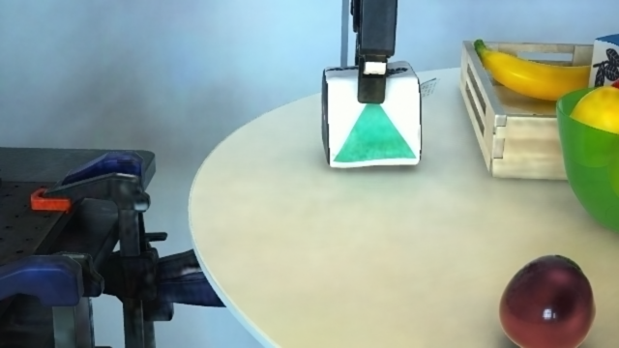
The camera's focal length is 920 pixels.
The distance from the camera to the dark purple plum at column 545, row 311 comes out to 48 cm.
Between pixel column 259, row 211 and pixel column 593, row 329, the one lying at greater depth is pixel column 259, row 211.
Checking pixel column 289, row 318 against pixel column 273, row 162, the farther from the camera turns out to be pixel column 273, row 162.
